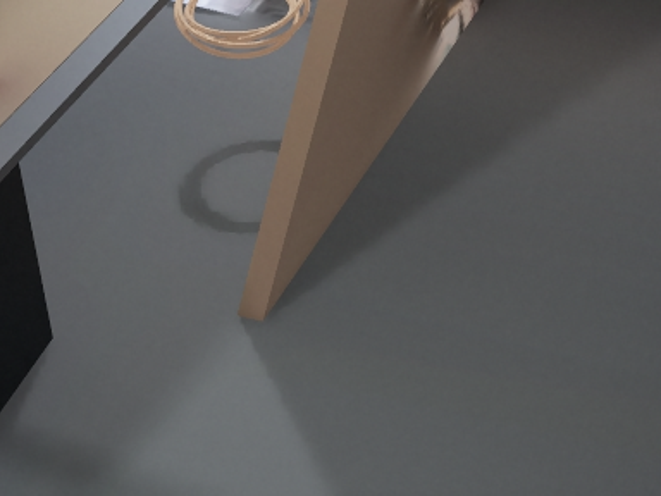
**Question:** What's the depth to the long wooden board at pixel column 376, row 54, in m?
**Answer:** About 4.44 m.

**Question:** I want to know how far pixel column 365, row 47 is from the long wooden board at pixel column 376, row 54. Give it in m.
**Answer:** About 0.09 m.

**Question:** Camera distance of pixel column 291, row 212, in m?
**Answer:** About 4.39 m.

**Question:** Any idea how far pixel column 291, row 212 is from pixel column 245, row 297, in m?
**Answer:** About 0.18 m.

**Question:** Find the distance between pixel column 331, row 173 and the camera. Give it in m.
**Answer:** About 4.52 m.

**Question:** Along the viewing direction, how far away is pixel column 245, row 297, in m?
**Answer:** About 4.52 m.

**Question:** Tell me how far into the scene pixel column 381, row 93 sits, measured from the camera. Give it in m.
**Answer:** About 4.60 m.

